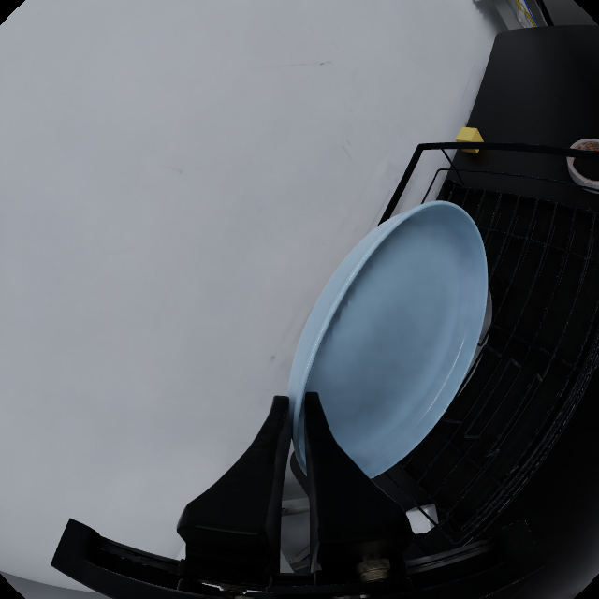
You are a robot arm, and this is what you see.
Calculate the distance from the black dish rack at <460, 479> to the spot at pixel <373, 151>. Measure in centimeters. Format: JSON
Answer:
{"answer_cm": 49.9}
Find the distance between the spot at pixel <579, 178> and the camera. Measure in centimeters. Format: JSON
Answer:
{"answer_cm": 21.2}
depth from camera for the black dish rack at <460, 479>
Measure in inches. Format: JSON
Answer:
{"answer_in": 9.7}
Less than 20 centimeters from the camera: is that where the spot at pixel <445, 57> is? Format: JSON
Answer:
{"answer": false}
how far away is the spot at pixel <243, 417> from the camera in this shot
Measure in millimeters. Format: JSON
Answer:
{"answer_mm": 477}
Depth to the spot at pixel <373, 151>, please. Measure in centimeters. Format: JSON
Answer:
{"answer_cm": 41.6}
